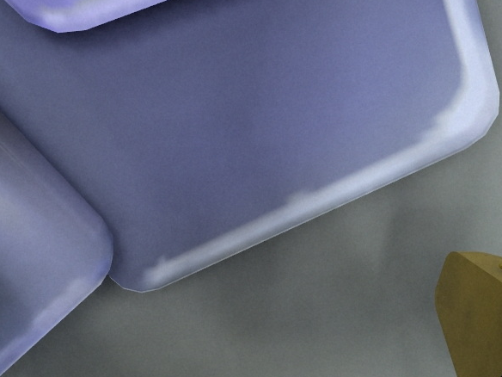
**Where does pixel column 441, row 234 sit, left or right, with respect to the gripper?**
Right

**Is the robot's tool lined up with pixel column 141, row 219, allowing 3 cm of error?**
Yep

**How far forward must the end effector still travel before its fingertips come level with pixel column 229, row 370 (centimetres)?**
2.5 cm

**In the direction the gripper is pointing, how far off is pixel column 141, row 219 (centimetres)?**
1.6 cm

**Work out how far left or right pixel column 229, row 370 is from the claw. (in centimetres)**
0.8 cm to the right

